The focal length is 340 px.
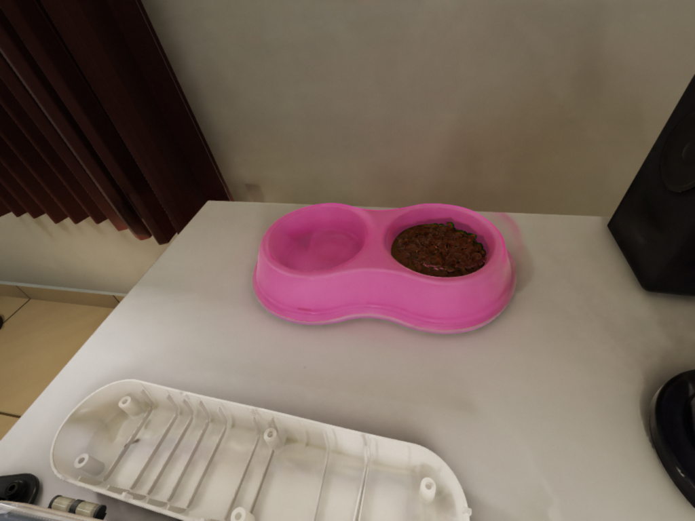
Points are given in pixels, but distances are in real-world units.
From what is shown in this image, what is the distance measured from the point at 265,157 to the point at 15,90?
44.3cm

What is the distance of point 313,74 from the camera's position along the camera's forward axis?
61.1cm

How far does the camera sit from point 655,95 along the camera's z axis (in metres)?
0.536

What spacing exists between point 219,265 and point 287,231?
7.5cm

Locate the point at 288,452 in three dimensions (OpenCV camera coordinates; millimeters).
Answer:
(-34, 111, 196)

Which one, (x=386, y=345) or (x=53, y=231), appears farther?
(x=53, y=231)

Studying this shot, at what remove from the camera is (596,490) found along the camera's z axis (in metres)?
0.173

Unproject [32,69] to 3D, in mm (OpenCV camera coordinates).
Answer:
(-522, -316, 557)

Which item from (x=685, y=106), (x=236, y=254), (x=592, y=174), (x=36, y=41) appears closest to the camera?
(x=685, y=106)

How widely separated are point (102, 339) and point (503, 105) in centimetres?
65.7

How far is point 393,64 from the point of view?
1.888 feet

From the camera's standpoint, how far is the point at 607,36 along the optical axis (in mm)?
498

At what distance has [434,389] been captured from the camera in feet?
0.716

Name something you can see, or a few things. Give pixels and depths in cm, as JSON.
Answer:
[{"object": "pink double bowl", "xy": [332, 270], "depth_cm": 25.2}]

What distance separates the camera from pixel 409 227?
0.309 m

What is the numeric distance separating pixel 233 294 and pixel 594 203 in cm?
72.4

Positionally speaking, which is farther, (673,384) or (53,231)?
(53,231)

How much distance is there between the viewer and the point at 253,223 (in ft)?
1.213
